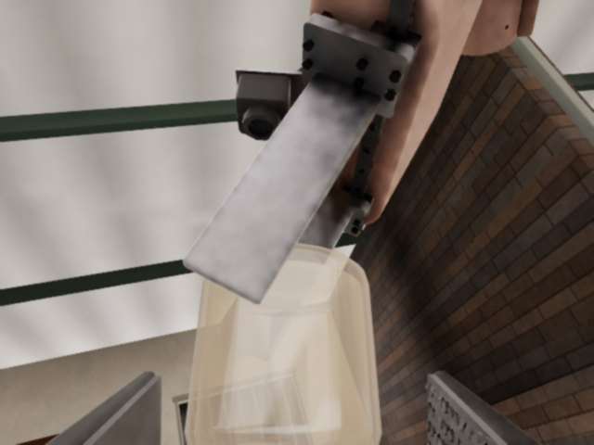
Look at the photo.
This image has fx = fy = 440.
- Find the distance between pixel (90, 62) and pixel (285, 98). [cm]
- Roughly 187.6 cm
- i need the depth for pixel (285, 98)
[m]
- Roughly 0.195 m
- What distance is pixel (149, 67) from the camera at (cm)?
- Roughly 185.8 cm
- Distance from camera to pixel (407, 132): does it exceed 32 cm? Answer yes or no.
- No
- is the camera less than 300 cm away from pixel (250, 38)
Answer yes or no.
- Yes
